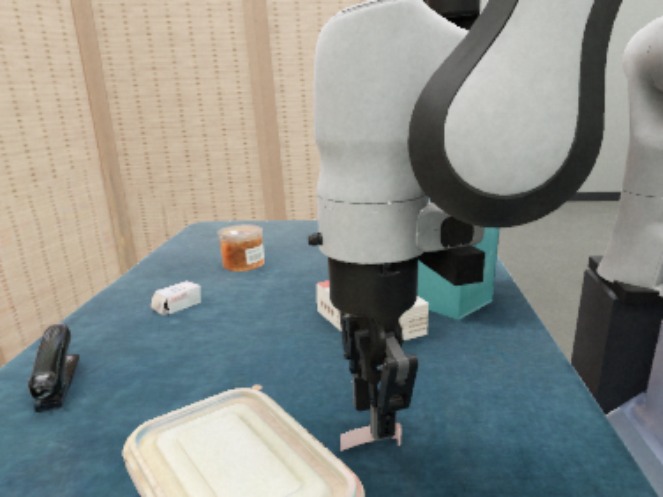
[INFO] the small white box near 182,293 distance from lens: 81 centimeters
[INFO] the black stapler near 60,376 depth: 57 centimeters
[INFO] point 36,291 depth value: 138 centimeters
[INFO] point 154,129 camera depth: 158 centimeters
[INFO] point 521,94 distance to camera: 26 centimeters
